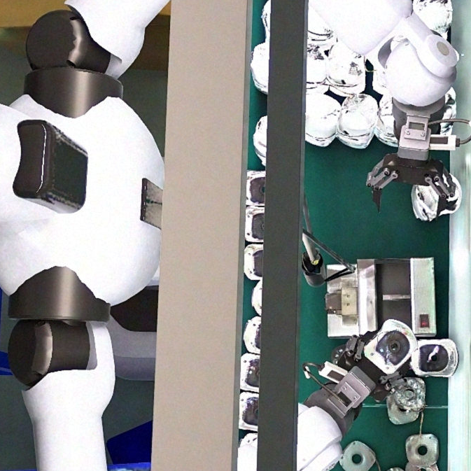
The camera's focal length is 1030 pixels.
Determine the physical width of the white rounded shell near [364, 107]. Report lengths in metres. roughly 0.06 meters
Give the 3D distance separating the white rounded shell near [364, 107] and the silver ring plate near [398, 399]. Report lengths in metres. roughly 0.53 meters
